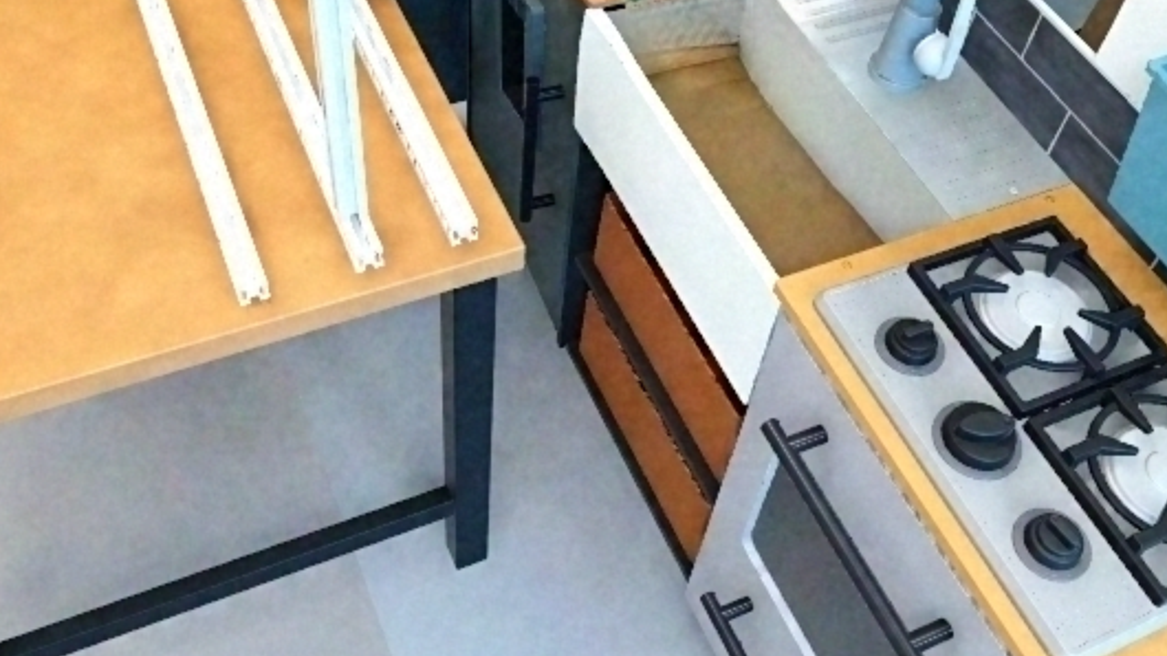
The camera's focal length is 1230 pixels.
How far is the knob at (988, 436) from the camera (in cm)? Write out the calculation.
Real span ≈ 4.8 cm
Edges: (942, 436), (1016, 436)
Apparent span = 1016 − 942 = 74 px
Distance = focal length × real span / apparent span = 1230 × 4.8 / 74 = 79.8 cm
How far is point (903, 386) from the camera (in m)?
0.82
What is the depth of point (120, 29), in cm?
98.9
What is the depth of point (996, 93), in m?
1.03
